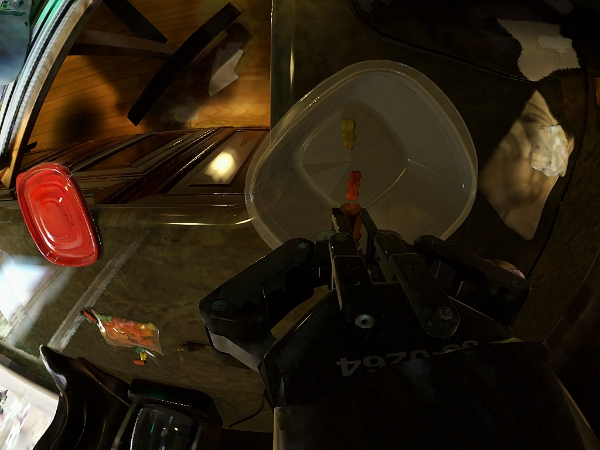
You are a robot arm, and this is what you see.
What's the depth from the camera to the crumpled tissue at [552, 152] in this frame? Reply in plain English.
From the viewpoint of this photo, the crumpled tissue at [552, 152] is 22.5 cm away.
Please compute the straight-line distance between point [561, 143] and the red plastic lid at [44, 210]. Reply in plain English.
From point [561, 143] to the red plastic lid at [44, 210] it is 66.9 cm.
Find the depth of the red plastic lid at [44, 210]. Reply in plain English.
The camera is separated from the red plastic lid at [44, 210] by 27.4 cm.
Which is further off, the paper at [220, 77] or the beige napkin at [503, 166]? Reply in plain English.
Looking at the paper at [220, 77] and the beige napkin at [503, 166], the one further back is the paper.
